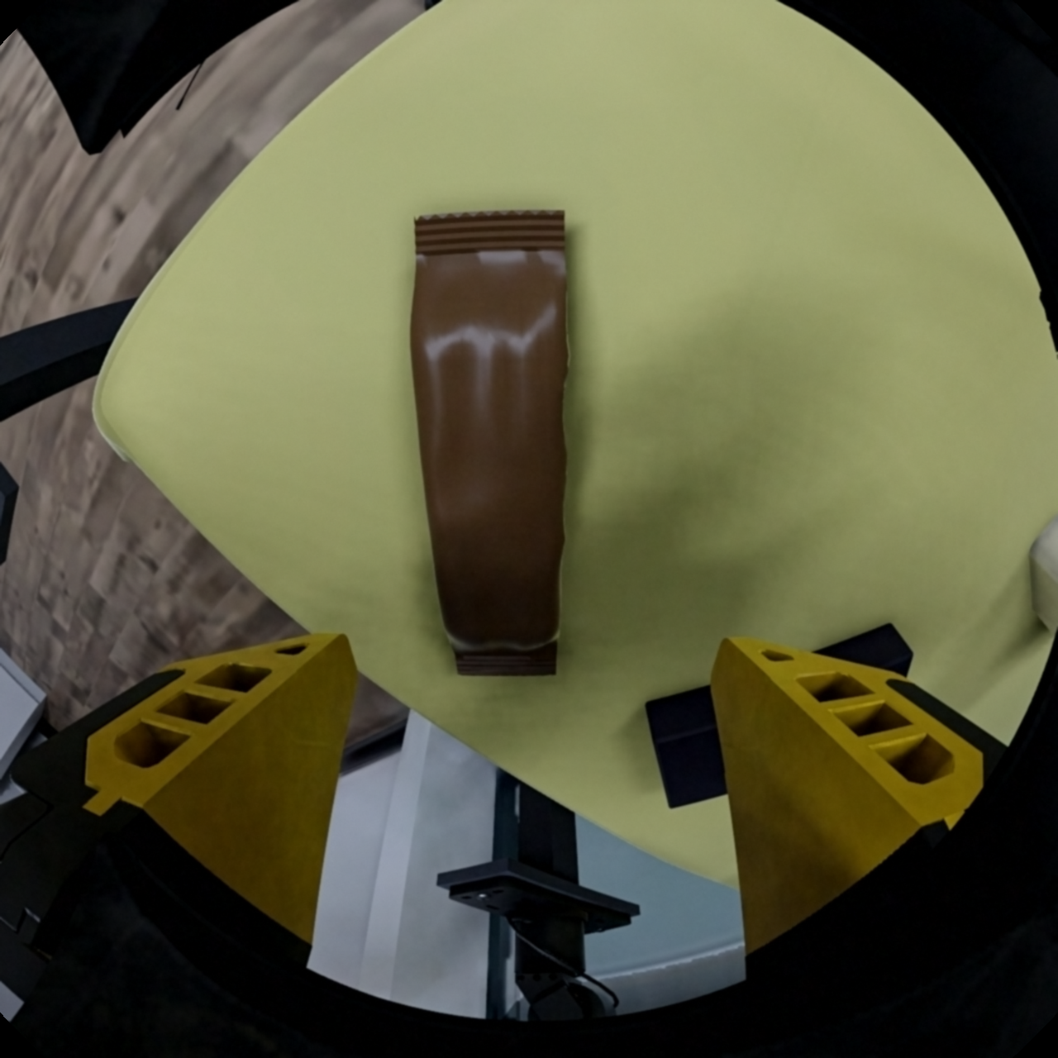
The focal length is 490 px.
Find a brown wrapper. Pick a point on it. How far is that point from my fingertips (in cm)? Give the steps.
Where the fingertips would meet: pixel (530, 660), depth ~ 9.7 cm
Brown wrapper: pixel (468, 457), depth ~ 13.6 cm
Ahead = object depth - fingertip depth = 13.6 - 9.7 = 3.9 cm
Right of the fingertips ~ -1.7 cm
Down from the fingertips ~ -4.6 cm
Straight-line distance = sqrt(ahead**2 + right**2 + down**2) = sqrt(3.9**2 + (-1.7)**2 + (-4.6)**2) = 6.3 cm
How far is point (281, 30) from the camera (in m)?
0.50
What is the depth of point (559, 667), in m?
0.22
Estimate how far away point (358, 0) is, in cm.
49.0
